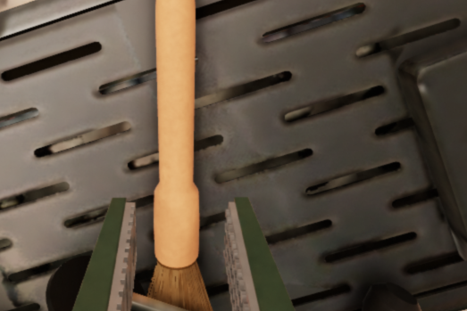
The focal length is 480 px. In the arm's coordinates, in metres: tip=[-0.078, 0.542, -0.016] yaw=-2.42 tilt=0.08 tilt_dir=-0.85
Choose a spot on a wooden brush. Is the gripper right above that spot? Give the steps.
Wooden brush: at (165, 282)
Spot straight below the gripper: (178, 185)
Offset right in the image: about -0.006 m
Offset up in the image: about -0.046 m
Image right, in the arm's axes = (cos(yaw), sin(yaw)) = (cos(-2.42), sin(-2.42)) = (-0.751, -0.661)
Image up, in the arm's axes = (-sin(yaw), cos(yaw)) = (0.661, -0.751)
Move = offset right * image right + offset up * image up = -0.006 * (-0.751, -0.661) + (-0.046) * (0.661, -0.751) = (-0.026, 0.039) m
Goal = tip + move = (-0.078, 0.542) + (-0.026, 0.039) = (-0.104, 0.581) m
Length of the move = sqrt((-0.026)^2 + 0.039^2) = 0.047 m
Lined up (within 0.02 m)? 0.047 >= 0.02, so no
